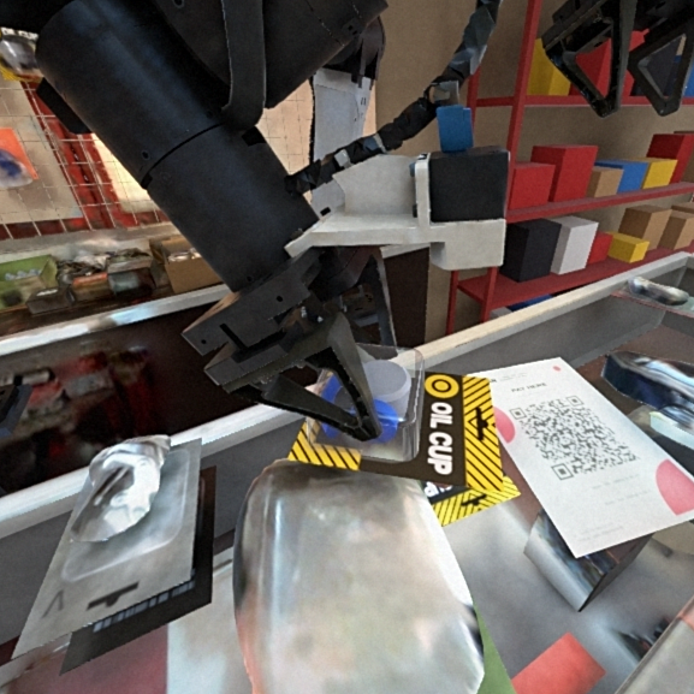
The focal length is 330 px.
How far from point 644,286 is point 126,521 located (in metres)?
0.796

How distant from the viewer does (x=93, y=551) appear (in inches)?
10.62

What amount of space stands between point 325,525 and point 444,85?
222mm

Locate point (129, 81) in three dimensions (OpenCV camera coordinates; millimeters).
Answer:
(-74, -94, 118)

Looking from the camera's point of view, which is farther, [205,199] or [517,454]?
[517,454]

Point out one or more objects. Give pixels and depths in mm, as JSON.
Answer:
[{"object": "grey pack", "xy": [123, 493], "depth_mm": 275}, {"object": "white qr code sheet", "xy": [595, 457], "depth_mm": 321}]

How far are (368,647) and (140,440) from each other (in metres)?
0.242

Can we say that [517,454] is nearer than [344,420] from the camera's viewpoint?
No

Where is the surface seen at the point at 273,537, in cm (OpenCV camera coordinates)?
(-3.7, 10.2, 20.4)

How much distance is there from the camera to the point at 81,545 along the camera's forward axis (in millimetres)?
274

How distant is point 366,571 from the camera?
0.604ft

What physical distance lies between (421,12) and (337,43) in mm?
1516

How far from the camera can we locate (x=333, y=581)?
0.183 meters

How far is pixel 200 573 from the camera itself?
294 millimetres

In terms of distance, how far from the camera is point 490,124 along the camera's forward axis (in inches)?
56.87

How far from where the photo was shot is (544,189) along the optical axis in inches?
52.40

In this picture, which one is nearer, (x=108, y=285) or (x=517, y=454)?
(x=517, y=454)

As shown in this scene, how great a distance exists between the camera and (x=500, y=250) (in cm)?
12.8
